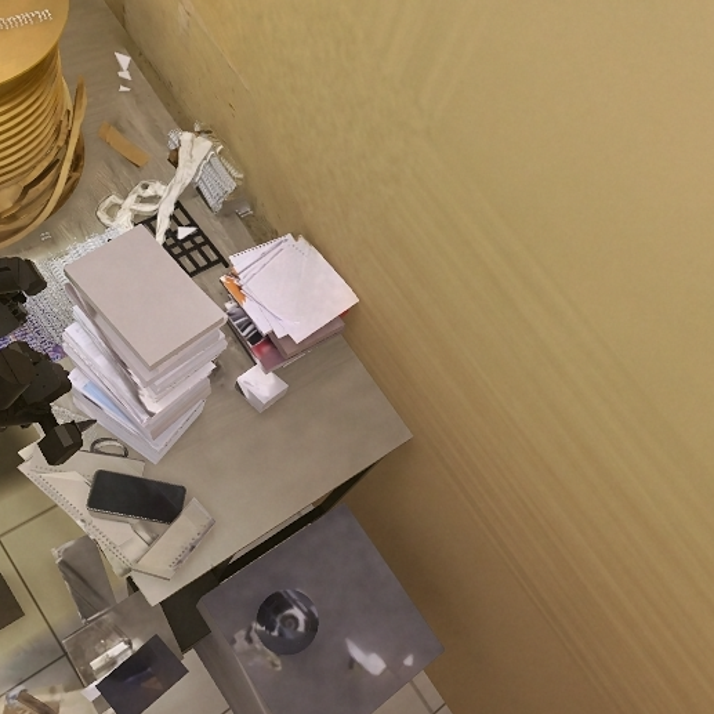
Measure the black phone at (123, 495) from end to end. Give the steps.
Actual span ~ 17.2 cm
Edge pixels: (90, 489), (183, 507)
Span in the image = sqrt((183 - 90)**2 + (507 - 489)**2) = 95 px
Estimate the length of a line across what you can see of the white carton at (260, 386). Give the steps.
Actual span ~ 9.0 cm
Edge pixels: (245, 371), (276, 401)
Span in the image = sqrt((276 - 245)**2 + (401 - 371)**2) = 43 px
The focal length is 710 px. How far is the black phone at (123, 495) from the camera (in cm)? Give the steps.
Depth = focal length * actual span / span in the image = 710 * 17.2 / 95 = 128.5 cm
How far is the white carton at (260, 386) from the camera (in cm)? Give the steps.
Depth = focal length * actual span / span in the image = 710 * 9.0 / 43 = 148.6 cm
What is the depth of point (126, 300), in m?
1.05
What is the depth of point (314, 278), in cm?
146.8
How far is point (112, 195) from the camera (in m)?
1.57
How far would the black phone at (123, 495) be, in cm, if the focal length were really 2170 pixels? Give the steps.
Depth = focal length * actual span / span in the image = 2170 * 17.2 / 95 = 392.9 cm
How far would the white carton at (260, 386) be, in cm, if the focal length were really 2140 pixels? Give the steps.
Depth = focal length * actual span / span in the image = 2140 * 9.0 / 43 = 447.9 cm
